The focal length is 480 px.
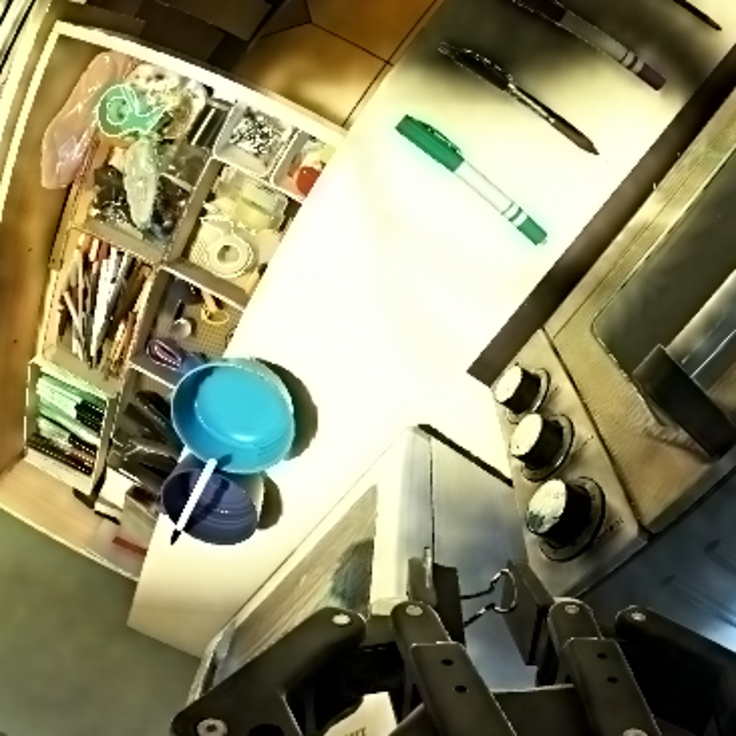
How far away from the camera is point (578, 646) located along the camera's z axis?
8.3cm

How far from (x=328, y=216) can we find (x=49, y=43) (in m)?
0.378

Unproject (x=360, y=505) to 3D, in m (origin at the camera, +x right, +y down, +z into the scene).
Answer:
(-0.006, 0.117, 0.398)

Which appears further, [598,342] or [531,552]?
[598,342]

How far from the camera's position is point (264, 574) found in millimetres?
576

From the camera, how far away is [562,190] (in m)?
0.343

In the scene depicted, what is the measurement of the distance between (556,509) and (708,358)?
10.0 cm

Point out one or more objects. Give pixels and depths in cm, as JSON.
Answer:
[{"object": "translucent pink bag", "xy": [65, 163], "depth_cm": 46.3}, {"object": "blue bowl", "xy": [246, 421], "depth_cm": 46.0}, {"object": "black binder clip", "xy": [443, 584], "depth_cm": 15.2}, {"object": "open wooden drawer", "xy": [17, 284], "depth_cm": 54.5}]

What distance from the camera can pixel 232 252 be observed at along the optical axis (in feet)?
1.942

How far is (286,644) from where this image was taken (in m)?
0.090

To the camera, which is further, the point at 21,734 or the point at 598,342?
the point at 21,734

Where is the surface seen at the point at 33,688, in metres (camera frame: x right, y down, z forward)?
(-0.540, 0.461, 0.501)

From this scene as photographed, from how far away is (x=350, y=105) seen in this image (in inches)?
44.50

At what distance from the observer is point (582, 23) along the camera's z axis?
0.881 feet

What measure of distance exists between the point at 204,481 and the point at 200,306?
28.4 cm

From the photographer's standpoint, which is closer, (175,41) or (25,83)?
(25,83)

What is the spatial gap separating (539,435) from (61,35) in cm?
57.9

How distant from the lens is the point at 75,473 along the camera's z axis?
0.728 metres
